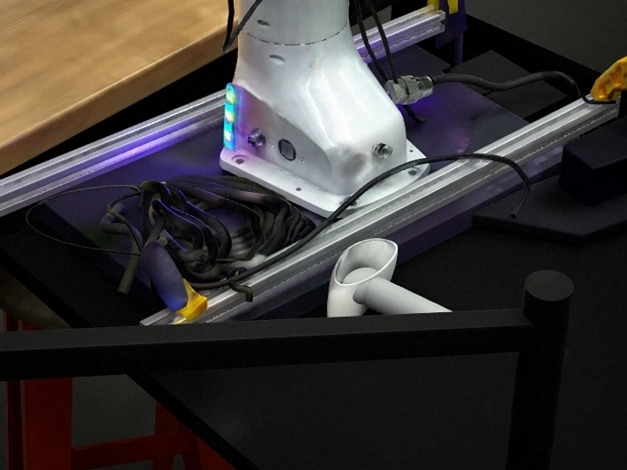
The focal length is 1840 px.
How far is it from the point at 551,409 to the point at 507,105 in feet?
2.309

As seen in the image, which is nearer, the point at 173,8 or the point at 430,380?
the point at 430,380

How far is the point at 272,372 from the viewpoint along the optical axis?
5.449ft

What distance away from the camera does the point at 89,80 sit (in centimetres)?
201.1

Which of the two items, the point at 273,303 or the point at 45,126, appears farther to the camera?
the point at 45,126

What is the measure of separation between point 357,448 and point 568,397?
0.200 meters

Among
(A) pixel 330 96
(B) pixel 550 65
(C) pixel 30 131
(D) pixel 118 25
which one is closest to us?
(A) pixel 330 96

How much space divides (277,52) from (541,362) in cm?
58.6

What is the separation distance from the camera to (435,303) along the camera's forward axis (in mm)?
1742

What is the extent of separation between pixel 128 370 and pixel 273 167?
69.8 cm

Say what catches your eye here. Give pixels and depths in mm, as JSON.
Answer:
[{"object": "black box", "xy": [596, 160], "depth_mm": 1818}]

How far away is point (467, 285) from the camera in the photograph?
176.3cm

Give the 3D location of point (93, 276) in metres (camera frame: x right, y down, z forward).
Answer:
(-0.211, 0.040, 1.774)

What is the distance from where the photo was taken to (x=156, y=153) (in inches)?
74.69

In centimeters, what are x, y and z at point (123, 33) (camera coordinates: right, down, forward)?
(-21.5, -22.8, 208.8)

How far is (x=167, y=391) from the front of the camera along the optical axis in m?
1.641

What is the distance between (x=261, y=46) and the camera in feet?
5.888

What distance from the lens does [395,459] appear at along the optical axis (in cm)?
157.1
